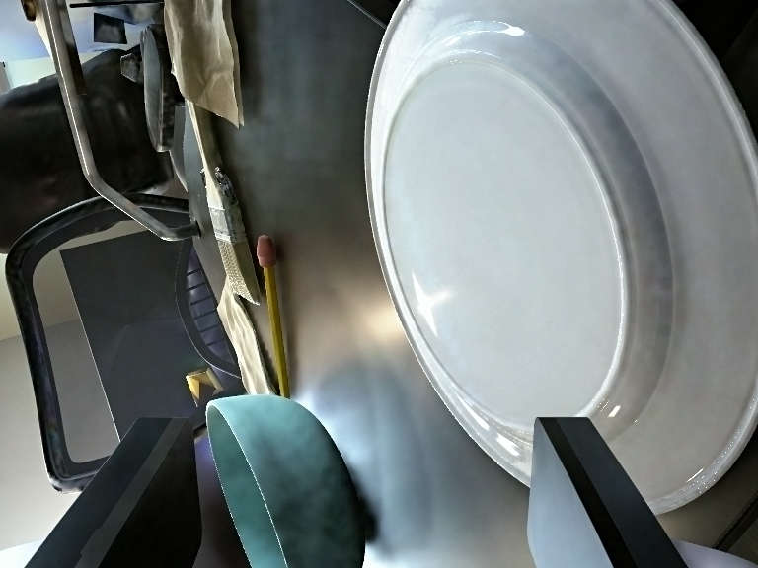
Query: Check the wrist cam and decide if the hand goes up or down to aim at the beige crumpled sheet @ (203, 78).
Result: Up.
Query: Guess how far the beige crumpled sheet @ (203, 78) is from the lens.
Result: 0.441 m.
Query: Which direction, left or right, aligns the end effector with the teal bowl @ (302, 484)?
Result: Left.
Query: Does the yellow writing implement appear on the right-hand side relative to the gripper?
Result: No.
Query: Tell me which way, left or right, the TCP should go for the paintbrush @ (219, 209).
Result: Left.
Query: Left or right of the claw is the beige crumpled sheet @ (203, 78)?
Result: Left.
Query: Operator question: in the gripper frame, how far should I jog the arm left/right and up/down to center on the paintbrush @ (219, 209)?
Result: Left 0.123 m, down 0.025 m.
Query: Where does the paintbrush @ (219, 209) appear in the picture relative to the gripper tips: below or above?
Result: Above.
